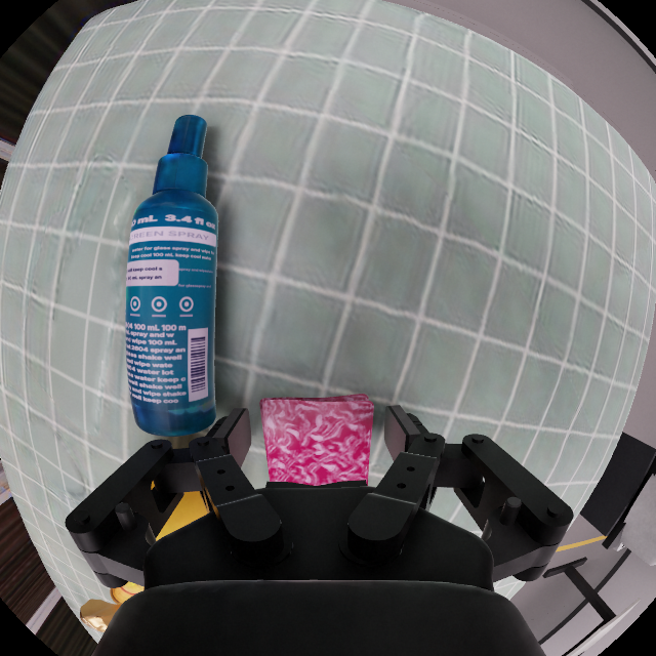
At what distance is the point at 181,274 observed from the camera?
0.349 feet

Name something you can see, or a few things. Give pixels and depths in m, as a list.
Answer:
- blue spray bottle (178, 354): 0.109 m

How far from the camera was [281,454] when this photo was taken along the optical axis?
14.9 centimetres

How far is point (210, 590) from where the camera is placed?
0.02m

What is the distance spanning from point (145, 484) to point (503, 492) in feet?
0.37

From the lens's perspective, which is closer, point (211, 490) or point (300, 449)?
point (211, 490)

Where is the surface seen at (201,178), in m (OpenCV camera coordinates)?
(-0.058, -0.069, 0.114)

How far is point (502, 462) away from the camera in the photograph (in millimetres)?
79

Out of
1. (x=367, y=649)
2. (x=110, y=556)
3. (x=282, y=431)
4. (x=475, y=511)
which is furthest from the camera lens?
(x=282, y=431)

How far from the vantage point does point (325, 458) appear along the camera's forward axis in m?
0.15

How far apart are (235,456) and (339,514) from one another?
66 mm

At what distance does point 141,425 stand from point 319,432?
8.9cm

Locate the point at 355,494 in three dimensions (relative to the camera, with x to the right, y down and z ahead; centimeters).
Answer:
(0.8, 4.8, 7.4)

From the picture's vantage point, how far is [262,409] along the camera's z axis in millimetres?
148

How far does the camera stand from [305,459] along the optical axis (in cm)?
15.1

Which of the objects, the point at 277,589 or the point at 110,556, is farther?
the point at 110,556

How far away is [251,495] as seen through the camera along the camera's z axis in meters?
0.07

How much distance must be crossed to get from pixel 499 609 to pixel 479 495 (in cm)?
8.3
